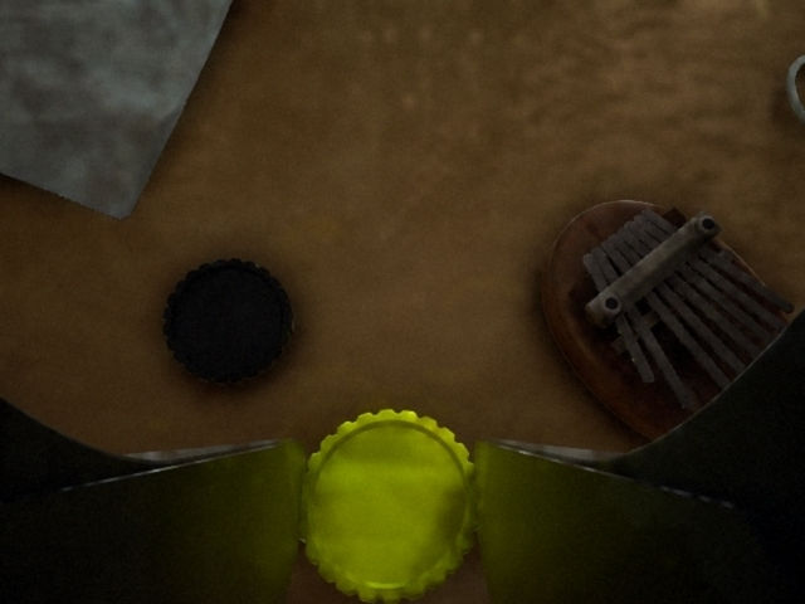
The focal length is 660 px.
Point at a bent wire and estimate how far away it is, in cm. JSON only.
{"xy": [791, 76], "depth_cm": 19.9}
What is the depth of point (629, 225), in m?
0.165
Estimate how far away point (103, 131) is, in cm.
18.3
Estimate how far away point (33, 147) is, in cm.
17.9
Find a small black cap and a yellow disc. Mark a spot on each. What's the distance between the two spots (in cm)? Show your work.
Small black cap: at (248, 322), depth ≈ 16.8 cm
Yellow disc: at (362, 508), depth ≈ 11.6 cm
Offset across the image ≈ 4.5 cm
Depth offset = 16.8 − 11.6 = 5.2 cm
Total distance = √(offset across the image² + depth offset²) = √(4.5² + 5.2²) = 6.9 cm
